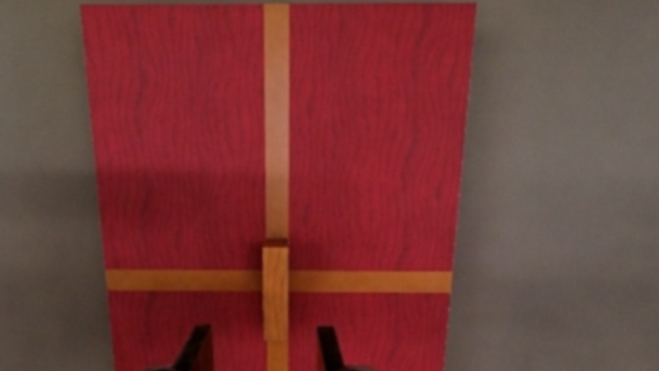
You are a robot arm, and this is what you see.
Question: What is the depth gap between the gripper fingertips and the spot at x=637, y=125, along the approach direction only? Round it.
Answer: Estimated 5 in.

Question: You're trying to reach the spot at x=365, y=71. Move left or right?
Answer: Going by the photo, right.

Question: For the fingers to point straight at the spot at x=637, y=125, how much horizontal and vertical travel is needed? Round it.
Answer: I'd say 10 in to the right and 4 in up.

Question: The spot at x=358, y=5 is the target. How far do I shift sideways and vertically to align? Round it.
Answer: Move 2 in to the right and 6 in up to align with the spot at x=358, y=5.

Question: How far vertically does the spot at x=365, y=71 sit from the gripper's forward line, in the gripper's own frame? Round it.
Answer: Go 5 in up.

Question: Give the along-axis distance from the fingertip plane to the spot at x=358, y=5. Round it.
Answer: Around 3 in to go.

